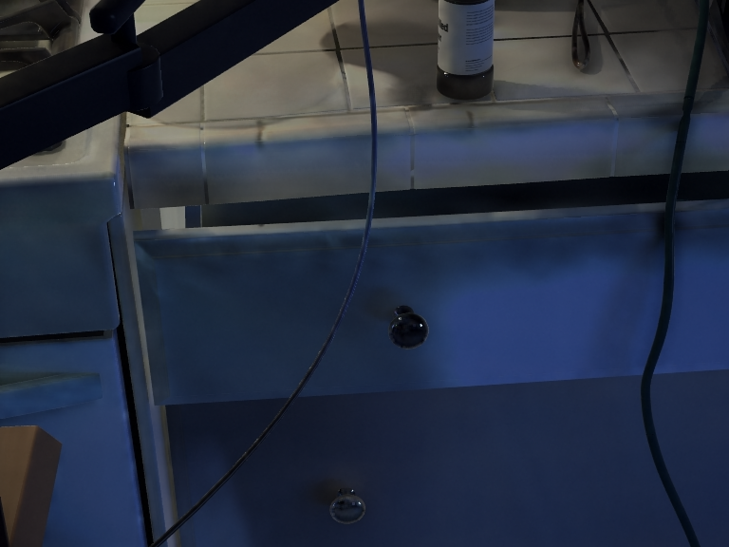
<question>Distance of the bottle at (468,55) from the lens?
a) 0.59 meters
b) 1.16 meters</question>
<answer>b) 1.16 meters</answer>
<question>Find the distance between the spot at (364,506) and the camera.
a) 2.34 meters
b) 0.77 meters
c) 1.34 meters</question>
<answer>c) 1.34 meters</answer>
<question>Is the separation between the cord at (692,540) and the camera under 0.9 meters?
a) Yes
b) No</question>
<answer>b) No</answer>
